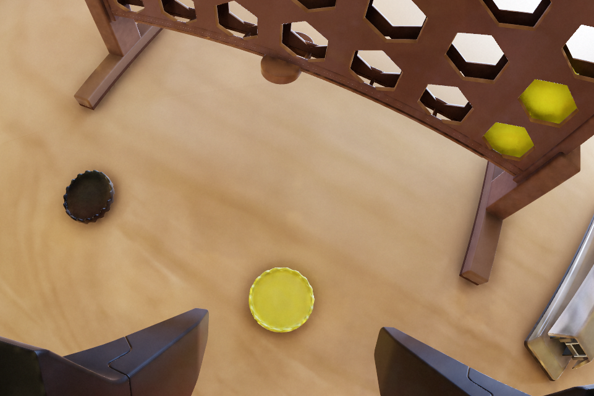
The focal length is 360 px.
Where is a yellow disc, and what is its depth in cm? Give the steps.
Position in the image: (269, 294)
Edge pixels: (248, 299), (313, 299)
Apparent span = 313 - 248 = 65 px
Physical span ≈ 3.2 cm
Depth = focal length · physical span / apparent span = 360 · 3.2 / 65 = 17.7 cm
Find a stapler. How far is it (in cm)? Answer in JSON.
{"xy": [560, 337], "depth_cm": 15.5}
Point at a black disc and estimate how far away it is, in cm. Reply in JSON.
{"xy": [96, 191], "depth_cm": 19.2}
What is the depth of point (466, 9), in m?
0.092
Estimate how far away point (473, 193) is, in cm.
19.9
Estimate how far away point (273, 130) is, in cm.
20.8
